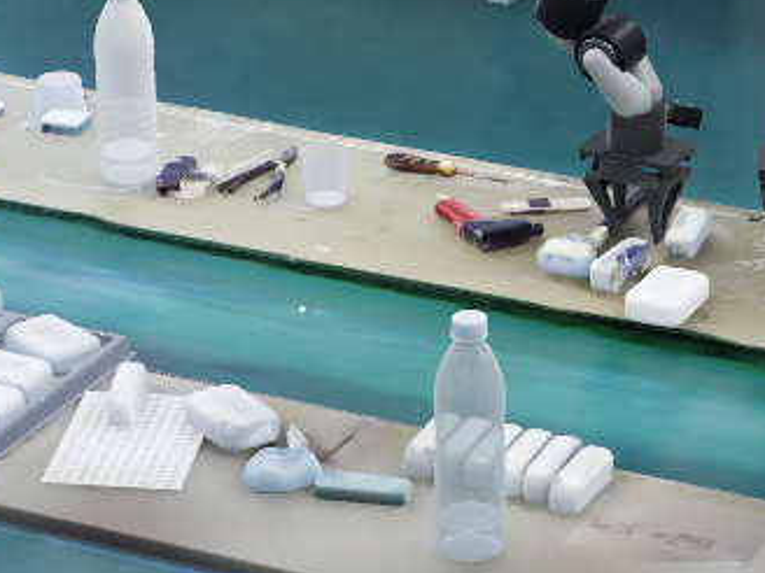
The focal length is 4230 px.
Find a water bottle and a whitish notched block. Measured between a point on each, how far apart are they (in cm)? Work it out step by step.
Water bottle: pixel (476, 383), depth ~ 359.5 cm
Whitish notched block: pixel (637, 252), depth ~ 422.2 cm
Offset across the image ~ 21.0 cm
Depth offset = 422.2 - 359.5 = 62.7 cm
Distance = sqrt(offset across the image**2 + depth offset**2) = sqrt(21.0**2 + 62.7**2) = 66.1 cm
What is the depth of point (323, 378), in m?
4.047
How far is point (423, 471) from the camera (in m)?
3.812
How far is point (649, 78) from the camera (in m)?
4.156
